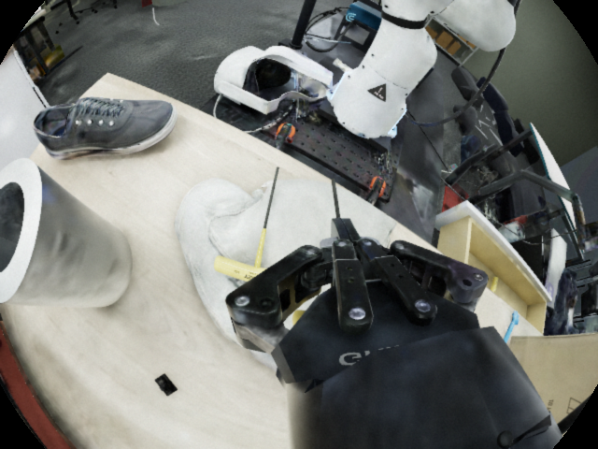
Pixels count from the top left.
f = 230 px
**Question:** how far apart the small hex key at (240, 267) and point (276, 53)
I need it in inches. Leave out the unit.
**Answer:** 15.4

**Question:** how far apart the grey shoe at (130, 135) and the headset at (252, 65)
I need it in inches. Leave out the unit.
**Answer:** 11.9

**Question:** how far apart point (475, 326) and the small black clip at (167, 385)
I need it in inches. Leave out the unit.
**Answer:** 10.6

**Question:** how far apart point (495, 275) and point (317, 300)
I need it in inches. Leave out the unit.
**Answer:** 33.3

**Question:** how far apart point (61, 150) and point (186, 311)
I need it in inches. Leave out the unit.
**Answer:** 11.3

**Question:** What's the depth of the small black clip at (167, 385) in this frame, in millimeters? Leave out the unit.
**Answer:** 178

